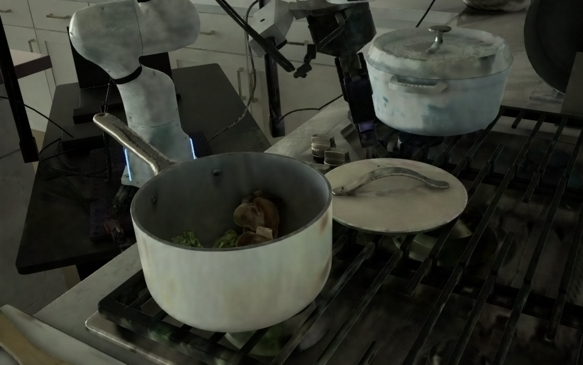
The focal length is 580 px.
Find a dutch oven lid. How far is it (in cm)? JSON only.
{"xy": [389, 48], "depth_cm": 101.5}
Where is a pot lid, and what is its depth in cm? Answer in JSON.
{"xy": [423, 202], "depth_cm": 75.3}
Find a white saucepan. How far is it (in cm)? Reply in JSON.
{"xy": [212, 194], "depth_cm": 68.8}
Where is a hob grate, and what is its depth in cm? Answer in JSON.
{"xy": [566, 277], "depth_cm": 62.6}
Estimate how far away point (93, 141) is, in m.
1.596
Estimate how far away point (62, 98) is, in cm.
200.8
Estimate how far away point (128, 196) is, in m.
1.280
